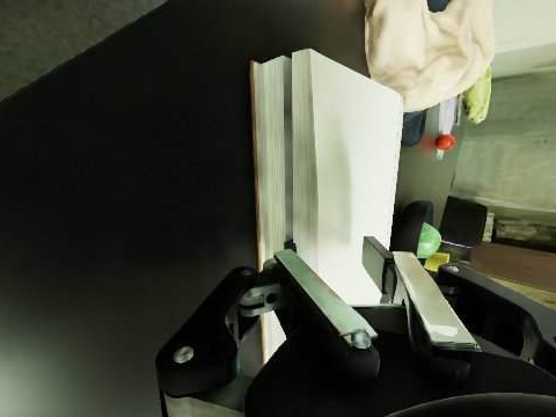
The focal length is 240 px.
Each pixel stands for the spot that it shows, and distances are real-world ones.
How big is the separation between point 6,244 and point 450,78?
399 mm

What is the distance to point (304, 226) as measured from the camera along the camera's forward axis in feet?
0.463

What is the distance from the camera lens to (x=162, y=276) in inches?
4.77

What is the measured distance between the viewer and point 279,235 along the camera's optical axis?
0.511 feet

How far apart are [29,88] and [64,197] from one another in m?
0.036

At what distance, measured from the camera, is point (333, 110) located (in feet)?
0.453

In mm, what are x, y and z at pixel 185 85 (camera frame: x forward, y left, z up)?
(116, 44, 59)

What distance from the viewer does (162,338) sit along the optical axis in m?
0.126

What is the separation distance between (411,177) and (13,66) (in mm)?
924

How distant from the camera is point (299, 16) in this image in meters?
0.169

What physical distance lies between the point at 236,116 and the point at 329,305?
114 mm

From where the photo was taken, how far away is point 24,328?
0.281ft

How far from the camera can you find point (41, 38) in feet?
1.883

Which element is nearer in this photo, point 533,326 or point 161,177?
point 533,326

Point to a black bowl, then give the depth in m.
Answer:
[408, 238], 0.432 m

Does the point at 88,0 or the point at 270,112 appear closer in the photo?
the point at 270,112

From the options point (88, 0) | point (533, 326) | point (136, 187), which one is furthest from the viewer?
point (88, 0)

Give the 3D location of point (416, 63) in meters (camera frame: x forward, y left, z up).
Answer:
(0.263, -0.153, 0.160)
